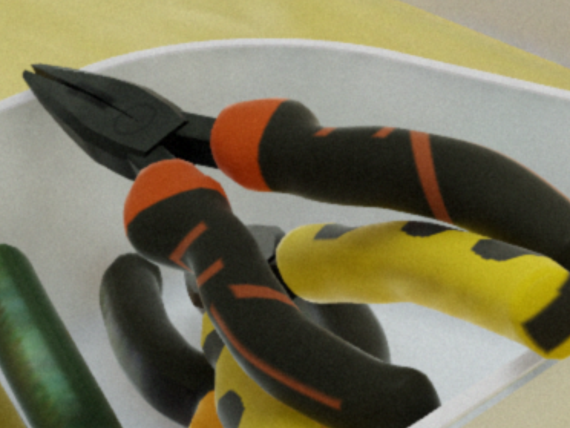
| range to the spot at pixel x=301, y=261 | 0.526 meters. |
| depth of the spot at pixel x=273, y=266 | 0.543 meters. |
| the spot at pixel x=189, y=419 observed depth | 0.534 meters. |
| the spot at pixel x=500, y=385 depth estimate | 0.435 meters. |
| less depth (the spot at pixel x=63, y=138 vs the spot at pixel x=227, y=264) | The spot at pixel x=227, y=264. |
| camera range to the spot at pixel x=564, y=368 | 0.452 meters. |
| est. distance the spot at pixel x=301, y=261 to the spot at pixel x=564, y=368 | 0.089 meters. |
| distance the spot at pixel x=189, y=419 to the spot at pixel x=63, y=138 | 0.081 meters. |
